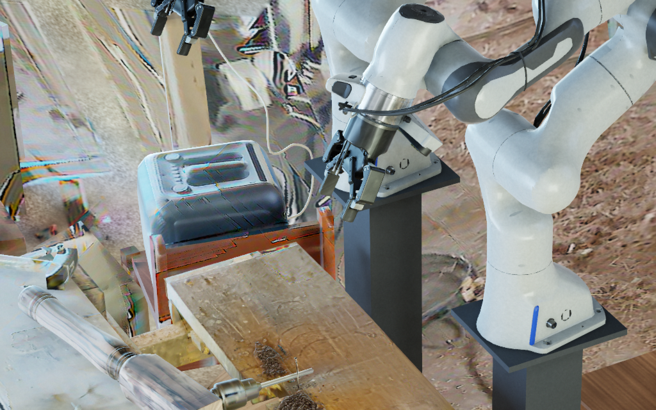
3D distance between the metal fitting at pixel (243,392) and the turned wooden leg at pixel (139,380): 0.2 meters
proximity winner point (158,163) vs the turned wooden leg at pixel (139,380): The turned wooden leg at pixel (139,380)
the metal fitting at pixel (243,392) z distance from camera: 3.9 meters
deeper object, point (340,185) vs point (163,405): Point (340,185)
